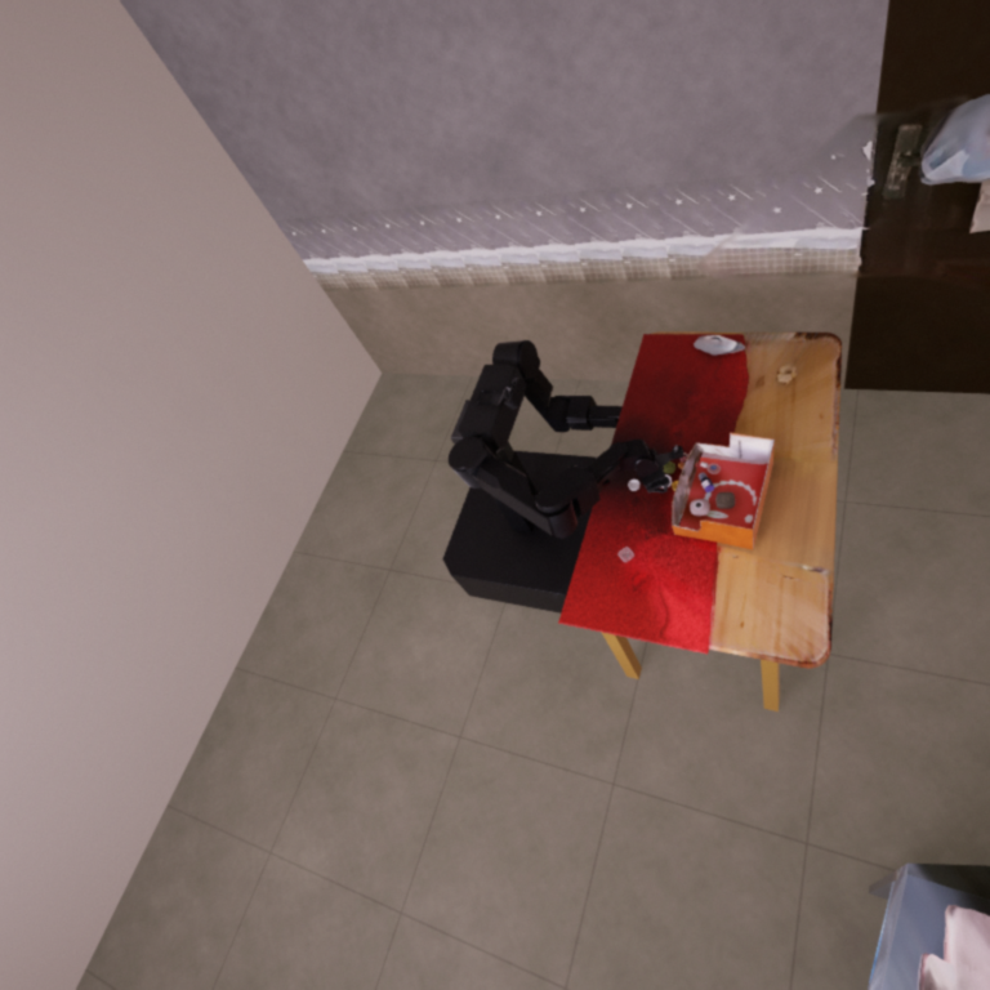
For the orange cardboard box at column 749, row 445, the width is 25 cm.
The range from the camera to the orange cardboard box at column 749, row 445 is 191 cm.
